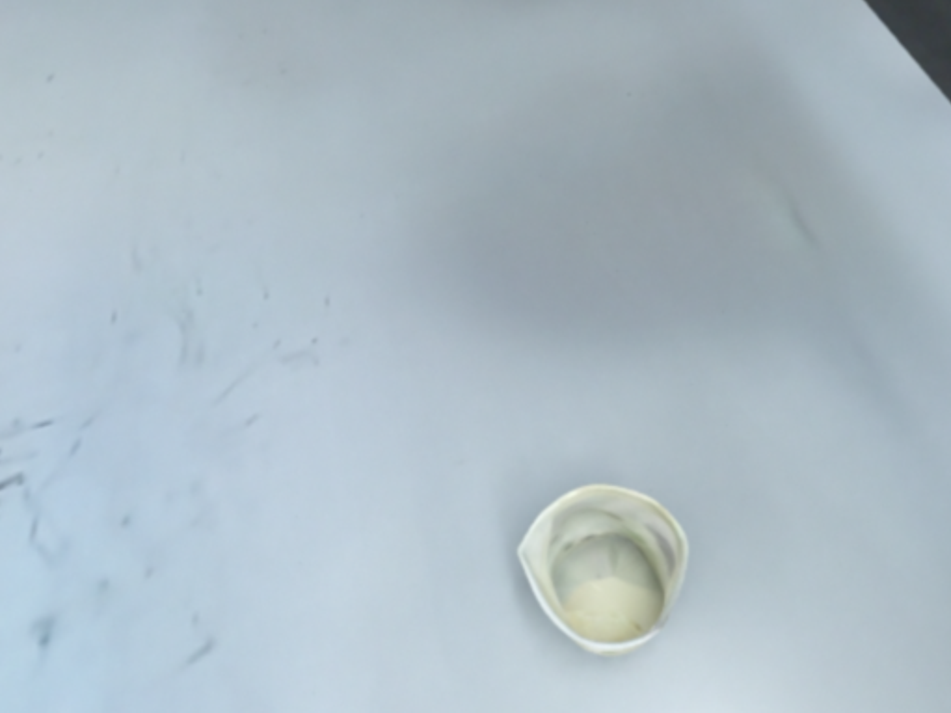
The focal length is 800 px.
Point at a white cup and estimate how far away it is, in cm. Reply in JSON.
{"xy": [602, 602], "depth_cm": 39.5}
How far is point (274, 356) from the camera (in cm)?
49.7
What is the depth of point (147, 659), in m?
0.398
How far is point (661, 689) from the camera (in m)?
0.374
